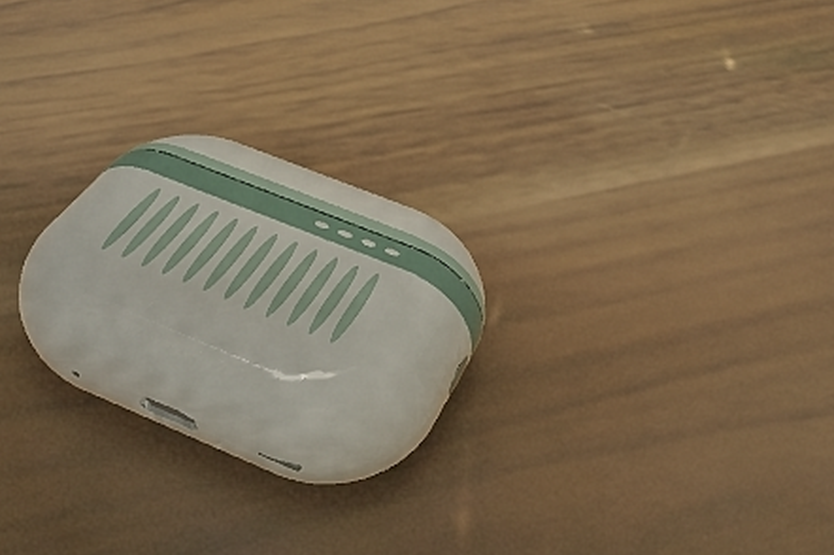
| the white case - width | 2 inches. |
